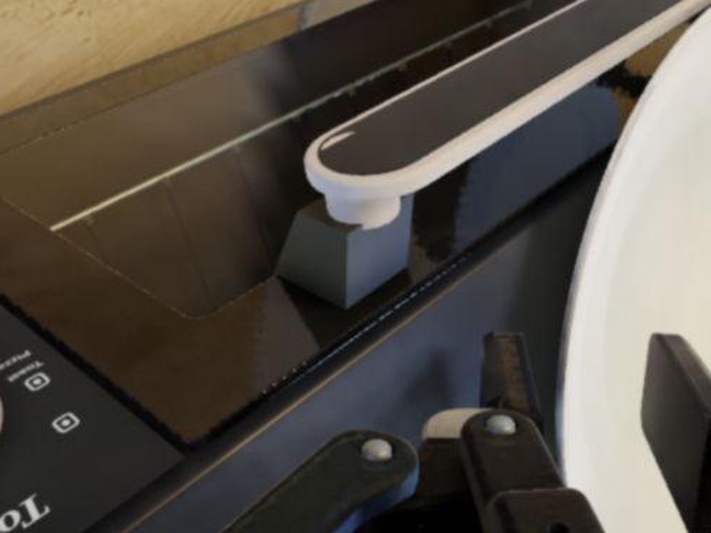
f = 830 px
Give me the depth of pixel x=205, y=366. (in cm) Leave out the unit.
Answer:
15.8
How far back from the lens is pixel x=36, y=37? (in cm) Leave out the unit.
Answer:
30.8
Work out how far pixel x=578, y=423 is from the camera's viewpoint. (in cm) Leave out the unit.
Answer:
19.8
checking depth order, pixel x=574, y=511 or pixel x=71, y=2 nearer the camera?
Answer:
pixel x=574, y=511
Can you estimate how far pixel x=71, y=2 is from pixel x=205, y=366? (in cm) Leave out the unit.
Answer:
20.6
